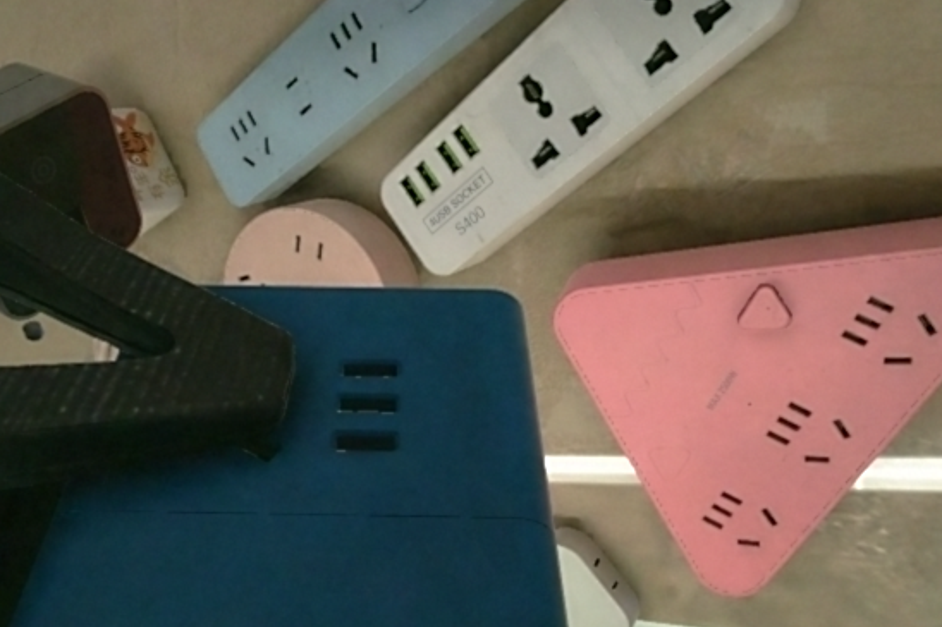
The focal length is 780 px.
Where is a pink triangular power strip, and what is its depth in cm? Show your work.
Pixel: (755, 399)
Edge pixels: (667, 252), (888, 444)
Size in pixels = sqrt((888 - 667)^2 + (444 - 252)^2) = 293 px
Actual size: about 9.5 cm
Distance from the camera = focal length * actual size / size in pixels = 780 * 9.5 / 293 = 25.3 cm
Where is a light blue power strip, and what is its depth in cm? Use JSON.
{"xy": [444, 9], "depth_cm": 28.9}
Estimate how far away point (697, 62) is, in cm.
24.8
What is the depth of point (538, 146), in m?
0.28
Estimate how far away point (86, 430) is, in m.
0.09
